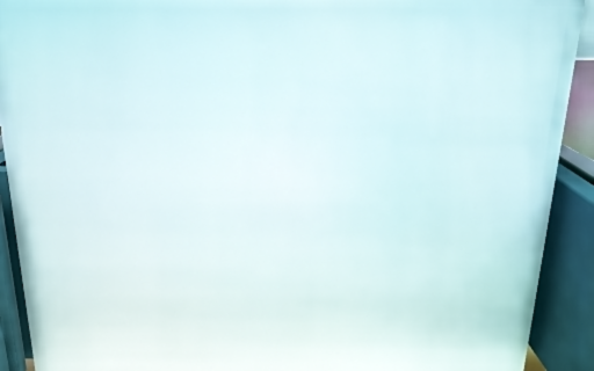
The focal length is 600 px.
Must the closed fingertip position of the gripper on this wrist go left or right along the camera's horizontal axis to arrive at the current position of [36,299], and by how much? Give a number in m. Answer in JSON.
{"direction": "left", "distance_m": 0.029}

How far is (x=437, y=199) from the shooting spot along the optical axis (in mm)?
67

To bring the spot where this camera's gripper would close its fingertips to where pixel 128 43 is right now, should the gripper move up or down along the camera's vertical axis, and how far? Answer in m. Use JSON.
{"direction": "up", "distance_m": 0.019}

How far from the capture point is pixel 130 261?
2.69 inches

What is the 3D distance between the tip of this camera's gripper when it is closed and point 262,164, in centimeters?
2.1

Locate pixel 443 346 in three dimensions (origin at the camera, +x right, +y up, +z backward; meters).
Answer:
(0.018, -0.020, -0.074)

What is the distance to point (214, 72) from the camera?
0.06 m

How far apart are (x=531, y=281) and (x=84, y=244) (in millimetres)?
53

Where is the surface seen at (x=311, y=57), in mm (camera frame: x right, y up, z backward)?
(2, 13, -62)

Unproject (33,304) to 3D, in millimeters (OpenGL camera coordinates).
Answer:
(-31, -14, -70)

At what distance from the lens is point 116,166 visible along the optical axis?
65mm

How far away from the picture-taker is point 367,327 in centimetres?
7.2

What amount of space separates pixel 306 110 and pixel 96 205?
0.03 meters

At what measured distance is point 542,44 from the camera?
0.204 ft

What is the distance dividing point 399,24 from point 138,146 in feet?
0.10

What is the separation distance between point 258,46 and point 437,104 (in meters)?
0.02

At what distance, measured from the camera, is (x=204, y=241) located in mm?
68

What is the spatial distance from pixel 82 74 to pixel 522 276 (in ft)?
0.18

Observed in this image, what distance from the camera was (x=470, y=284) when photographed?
71 mm

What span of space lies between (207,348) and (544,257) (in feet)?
0.14

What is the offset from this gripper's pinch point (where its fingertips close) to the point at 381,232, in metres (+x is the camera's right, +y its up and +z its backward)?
(0.012, 0.000, 0.017)

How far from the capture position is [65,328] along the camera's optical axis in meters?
0.07
